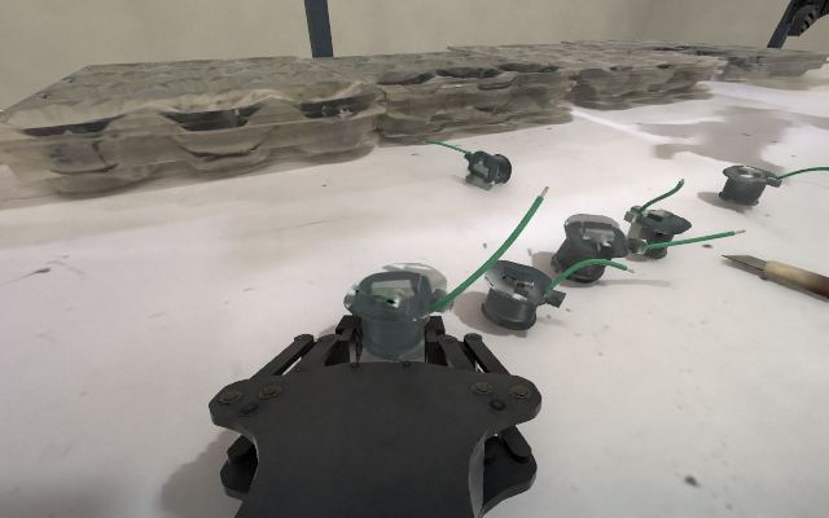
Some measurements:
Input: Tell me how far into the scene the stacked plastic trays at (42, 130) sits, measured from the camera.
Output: Roughly 278 mm from the viewpoint.
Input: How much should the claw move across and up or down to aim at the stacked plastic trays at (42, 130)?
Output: I'd say 297 mm left and 113 mm up.
